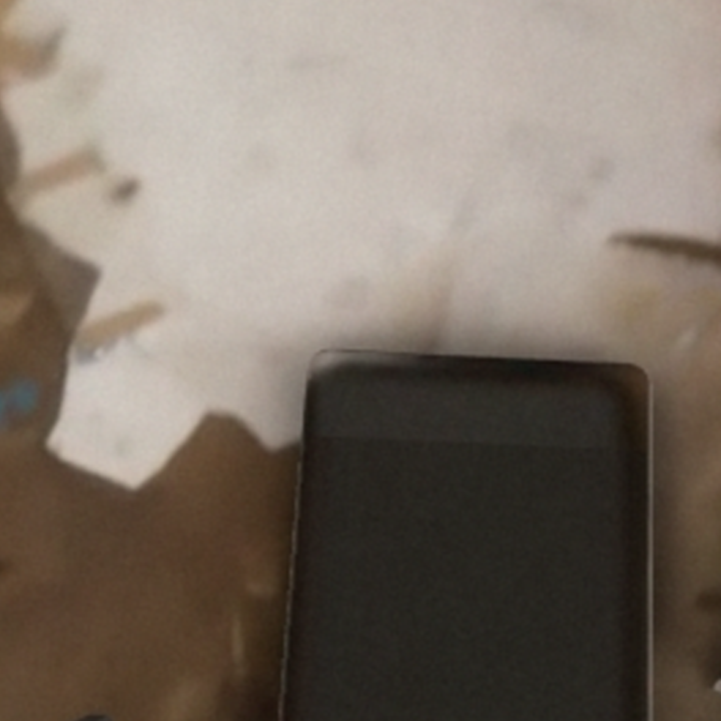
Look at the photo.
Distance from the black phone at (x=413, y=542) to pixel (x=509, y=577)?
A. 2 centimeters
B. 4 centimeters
A
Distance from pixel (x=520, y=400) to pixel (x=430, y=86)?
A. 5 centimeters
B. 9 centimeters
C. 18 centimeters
B
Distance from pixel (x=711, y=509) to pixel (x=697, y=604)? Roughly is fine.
2 centimeters
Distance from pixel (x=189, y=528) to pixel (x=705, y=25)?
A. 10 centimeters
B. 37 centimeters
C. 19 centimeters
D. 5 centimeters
C
